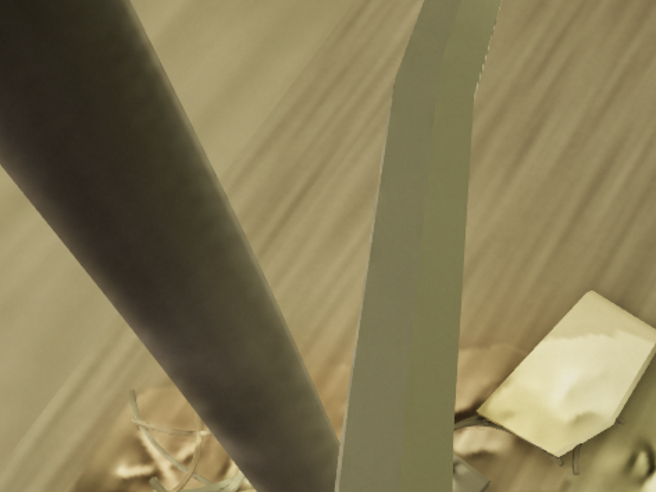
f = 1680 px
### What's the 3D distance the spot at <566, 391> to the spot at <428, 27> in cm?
158.2

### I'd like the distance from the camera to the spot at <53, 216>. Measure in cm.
18.7

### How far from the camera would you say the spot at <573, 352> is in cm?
166.5

